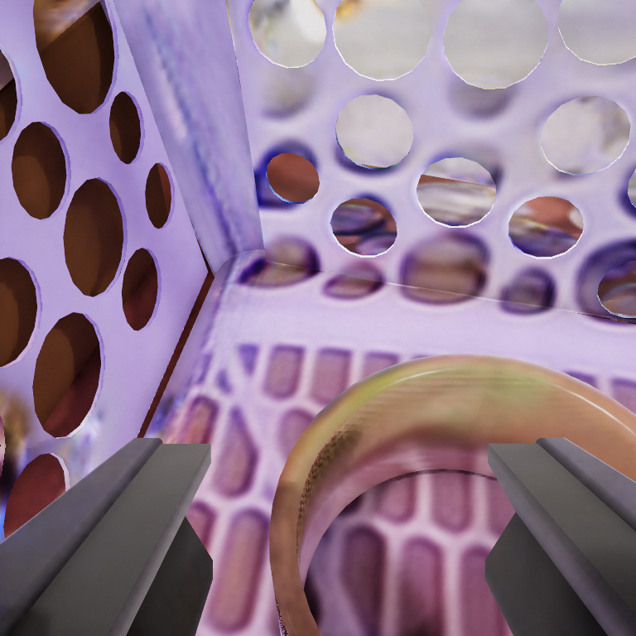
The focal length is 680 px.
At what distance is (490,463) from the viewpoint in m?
0.102

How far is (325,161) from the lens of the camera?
0.708ft

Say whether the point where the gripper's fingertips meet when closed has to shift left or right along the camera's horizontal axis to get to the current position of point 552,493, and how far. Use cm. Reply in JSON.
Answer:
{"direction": "right", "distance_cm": 2.4}

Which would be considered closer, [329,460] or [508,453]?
[508,453]

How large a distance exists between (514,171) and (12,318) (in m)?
0.148

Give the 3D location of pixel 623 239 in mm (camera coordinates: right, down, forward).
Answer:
(94, -24, 208)

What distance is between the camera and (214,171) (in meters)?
0.226

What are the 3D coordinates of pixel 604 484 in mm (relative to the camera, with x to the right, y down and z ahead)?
(35, 20, 83)

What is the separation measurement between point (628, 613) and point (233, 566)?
0.129 m

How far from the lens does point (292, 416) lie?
0.200m

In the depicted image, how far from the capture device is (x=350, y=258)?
0.770ft

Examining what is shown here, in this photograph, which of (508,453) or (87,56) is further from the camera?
(87,56)

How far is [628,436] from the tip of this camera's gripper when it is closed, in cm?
6.9

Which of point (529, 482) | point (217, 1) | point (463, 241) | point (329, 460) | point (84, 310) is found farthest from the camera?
point (463, 241)

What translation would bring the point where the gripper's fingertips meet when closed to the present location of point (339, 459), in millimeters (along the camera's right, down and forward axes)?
(0, 2, 48)

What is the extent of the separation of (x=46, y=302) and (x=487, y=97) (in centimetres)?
13.0

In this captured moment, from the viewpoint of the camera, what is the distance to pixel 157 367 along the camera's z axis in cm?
20.8

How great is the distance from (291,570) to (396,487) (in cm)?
6.8

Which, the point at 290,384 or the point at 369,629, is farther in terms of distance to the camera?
the point at 290,384

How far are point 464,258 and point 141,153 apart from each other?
107mm

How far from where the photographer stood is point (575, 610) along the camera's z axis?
0.257ft

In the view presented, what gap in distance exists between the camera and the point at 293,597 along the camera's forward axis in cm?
11.9

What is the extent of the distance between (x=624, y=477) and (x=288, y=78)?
0.157 metres

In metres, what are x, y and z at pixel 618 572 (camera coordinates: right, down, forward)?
(0.028, 0.023, 0.062)

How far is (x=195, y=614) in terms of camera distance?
3.56 inches

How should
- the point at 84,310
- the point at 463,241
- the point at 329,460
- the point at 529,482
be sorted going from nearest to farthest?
1. the point at 529,482
2. the point at 329,460
3. the point at 84,310
4. the point at 463,241

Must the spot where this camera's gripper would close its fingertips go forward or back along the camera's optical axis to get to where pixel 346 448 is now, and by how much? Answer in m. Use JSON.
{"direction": "forward", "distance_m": 0.048}
